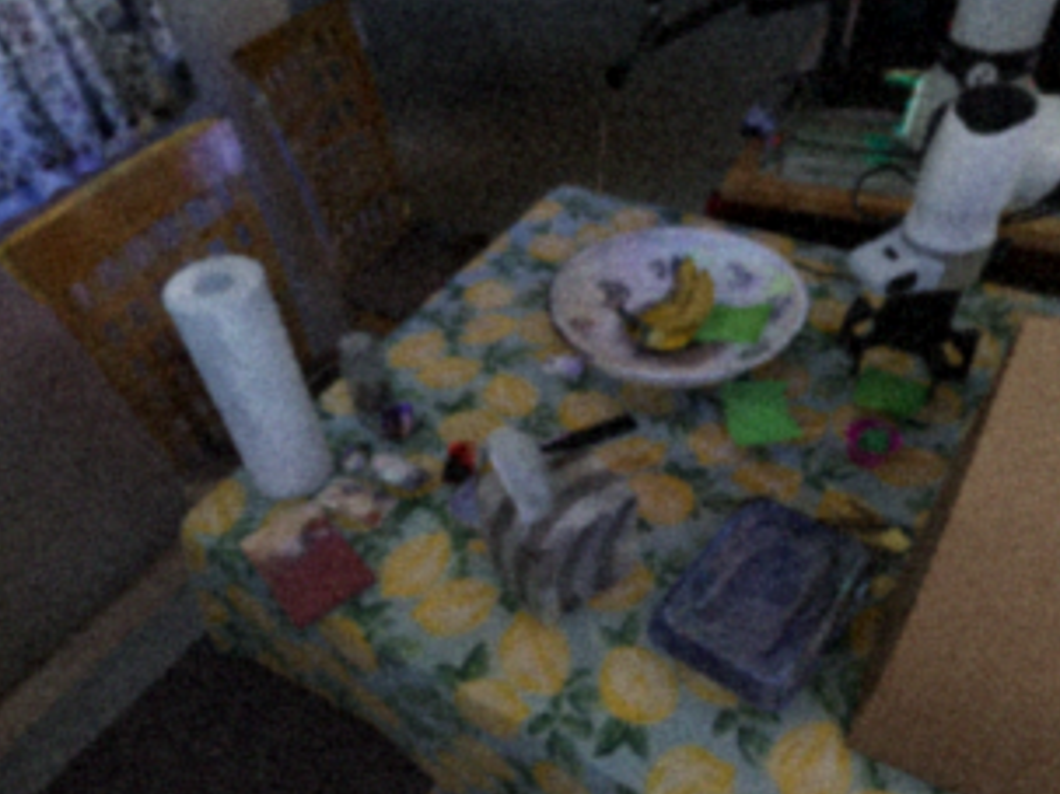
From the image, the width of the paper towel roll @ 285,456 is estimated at 0.10 m.
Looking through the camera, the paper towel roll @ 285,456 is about 0.92 m away.
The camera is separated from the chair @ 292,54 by 1.51 m.
